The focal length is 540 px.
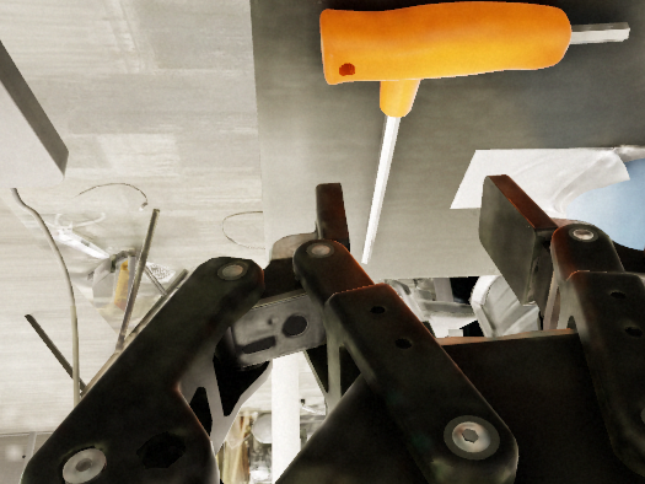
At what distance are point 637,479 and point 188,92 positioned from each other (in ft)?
5.246

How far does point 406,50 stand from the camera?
0.153 m

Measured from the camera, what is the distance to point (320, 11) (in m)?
0.162

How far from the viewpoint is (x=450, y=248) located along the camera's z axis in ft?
1.018

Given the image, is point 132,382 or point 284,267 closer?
point 132,382

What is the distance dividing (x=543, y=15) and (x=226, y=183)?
184.9cm

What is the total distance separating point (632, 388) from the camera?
71mm

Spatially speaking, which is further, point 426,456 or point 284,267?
point 284,267

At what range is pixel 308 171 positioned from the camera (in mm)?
235

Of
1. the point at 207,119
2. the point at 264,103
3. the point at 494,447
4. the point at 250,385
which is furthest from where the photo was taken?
the point at 207,119

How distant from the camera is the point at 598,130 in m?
0.220

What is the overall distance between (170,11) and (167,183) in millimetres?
741

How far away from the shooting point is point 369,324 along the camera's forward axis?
0.085m

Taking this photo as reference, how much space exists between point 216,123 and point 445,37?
1.583 meters

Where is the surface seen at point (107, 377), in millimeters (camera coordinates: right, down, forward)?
(-32, 21, 83)

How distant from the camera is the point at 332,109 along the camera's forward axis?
0.201m

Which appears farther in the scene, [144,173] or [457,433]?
[144,173]

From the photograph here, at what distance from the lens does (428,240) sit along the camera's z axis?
0.981 ft

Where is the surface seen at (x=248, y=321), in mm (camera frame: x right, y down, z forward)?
(-15, 16, 109)

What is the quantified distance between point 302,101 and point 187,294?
0.113 meters

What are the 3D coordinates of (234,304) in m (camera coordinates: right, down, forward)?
(-0.016, 0.012, 0.102)

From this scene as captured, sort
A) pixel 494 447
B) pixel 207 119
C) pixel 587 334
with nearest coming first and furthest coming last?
pixel 494 447, pixel 587 334, pixel 207 119

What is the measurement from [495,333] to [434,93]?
1597mm
